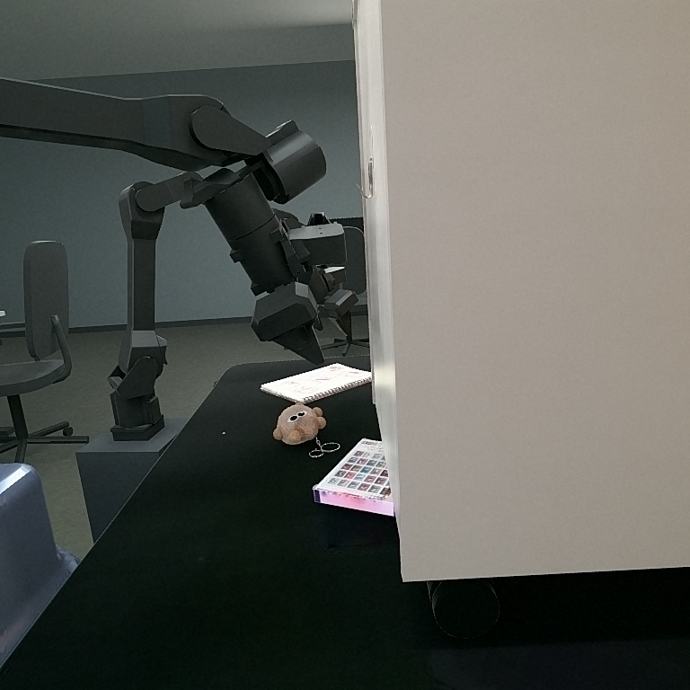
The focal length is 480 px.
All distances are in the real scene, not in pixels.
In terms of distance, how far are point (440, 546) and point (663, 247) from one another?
9.52 inches

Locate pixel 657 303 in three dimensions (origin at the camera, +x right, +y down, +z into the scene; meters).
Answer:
(0.194, -0.026, 0.297)

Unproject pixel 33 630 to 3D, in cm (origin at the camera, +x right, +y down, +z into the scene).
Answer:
(-26.4, 24.2, 40.5)

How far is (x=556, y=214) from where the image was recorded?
0.285 m

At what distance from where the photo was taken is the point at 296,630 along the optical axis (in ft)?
1.272

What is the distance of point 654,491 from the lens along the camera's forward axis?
1.073ft

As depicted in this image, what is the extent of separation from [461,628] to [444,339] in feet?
0.760

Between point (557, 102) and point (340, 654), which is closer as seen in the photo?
point (557, 102)

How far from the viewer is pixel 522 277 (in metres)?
0.293

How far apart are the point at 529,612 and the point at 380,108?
1.344ft

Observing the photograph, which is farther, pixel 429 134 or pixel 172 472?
pixel 172 472

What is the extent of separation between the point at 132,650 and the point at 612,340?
42.4 centimetres

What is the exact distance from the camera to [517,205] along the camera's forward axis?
28.3 centimetres

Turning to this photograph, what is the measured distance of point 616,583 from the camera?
41.6cm

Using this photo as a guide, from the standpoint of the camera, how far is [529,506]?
0.330m

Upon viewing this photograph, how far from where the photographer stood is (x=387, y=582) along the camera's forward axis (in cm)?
43.4

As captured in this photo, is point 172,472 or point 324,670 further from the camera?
point 172,472
